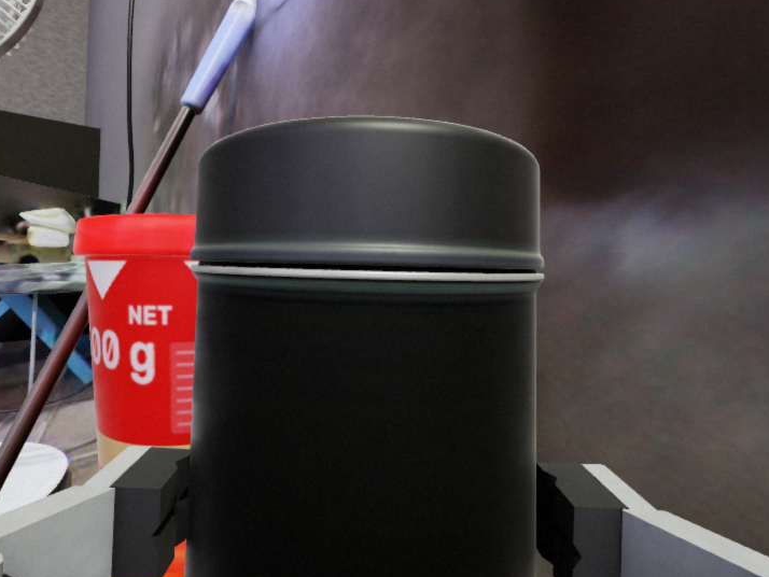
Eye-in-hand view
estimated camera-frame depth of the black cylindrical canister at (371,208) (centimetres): 6
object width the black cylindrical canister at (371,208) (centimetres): 2
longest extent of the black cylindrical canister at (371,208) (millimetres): 65
